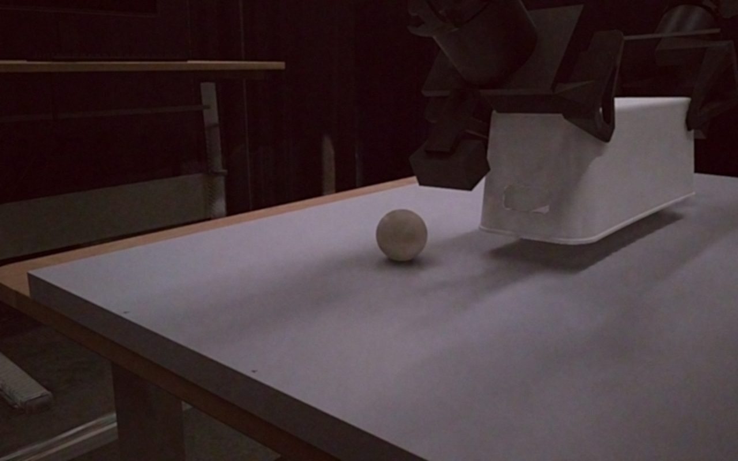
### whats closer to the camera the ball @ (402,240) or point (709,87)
ball @ (402,240)

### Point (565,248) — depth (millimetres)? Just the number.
557

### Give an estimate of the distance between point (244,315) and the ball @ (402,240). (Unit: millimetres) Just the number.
142

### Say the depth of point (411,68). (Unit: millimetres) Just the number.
2258

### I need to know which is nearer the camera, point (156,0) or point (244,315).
point (244,315)

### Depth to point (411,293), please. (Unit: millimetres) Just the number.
448

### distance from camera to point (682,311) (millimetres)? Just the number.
420

